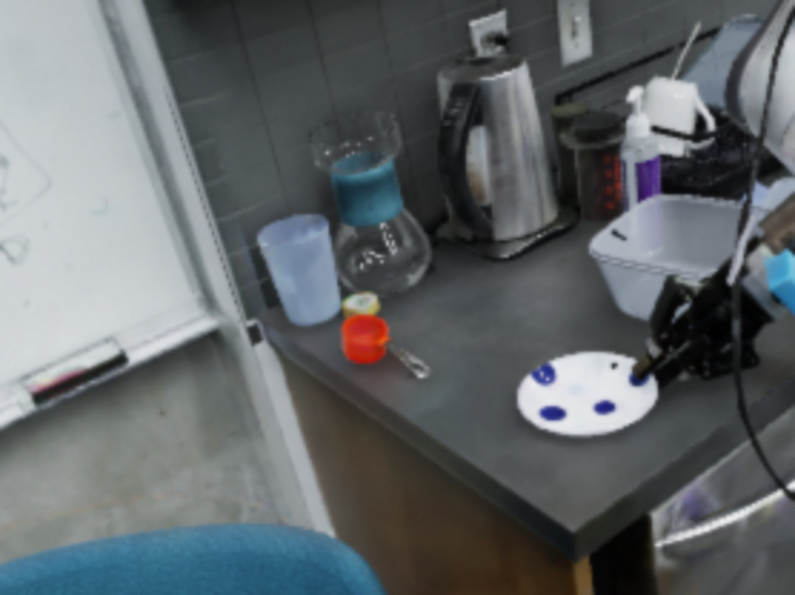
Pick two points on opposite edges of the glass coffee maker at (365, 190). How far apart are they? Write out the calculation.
Physical size ≈ 23.5 cm
Opposite edges: (347, 117), (391, 294)
Apparent size = √((391 − 347)² + (294 − 117)²) = 182 px
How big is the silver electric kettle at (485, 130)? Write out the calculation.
Physical size ≈ 24.1 cm
Opposite edges: (470, 57), (509, 240)
Apparent size = √((509 − 470)² + (240 − 57)²) = 187 px
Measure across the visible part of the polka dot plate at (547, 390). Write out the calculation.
Physical size ≈ 14.0 cm
Opposite edges: (517, 393), (657, 393)
Apparent size = 657 − 517 = 140 px
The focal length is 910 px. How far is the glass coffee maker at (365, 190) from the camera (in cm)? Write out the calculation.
Distance from the camera = focal length × physical size / apparent size = 910 × 23.5 / 182 = 117.5 cm
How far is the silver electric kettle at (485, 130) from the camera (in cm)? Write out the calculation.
Distance from the camera = focal length × physical size / apparent size = 910 × 24.1 / 187 = 117.3 cm
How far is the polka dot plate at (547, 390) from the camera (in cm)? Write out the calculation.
Distance from the camera = focal length × physical size / apparent size = 910 × 14.0 / 140 = 91.0 cm
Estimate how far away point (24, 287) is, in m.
1.159
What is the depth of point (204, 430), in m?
1.423
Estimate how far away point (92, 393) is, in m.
1.289
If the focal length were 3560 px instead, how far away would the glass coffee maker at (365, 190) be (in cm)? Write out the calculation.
Distance from the camera = focal length × physical size / apparent size = 3560 × 23.5 / 182 = 459.7 cm
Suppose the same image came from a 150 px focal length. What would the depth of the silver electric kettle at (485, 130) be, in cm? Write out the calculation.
Distance from the camera = focal length × physical size / apparent size = 150 × 24.1 / 187 = 19.3 cm
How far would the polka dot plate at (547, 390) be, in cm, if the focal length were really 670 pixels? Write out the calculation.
Distance from the camera = focal length × physical size / apparent size = 670 × 14.0 / 140 = 67.0 cm
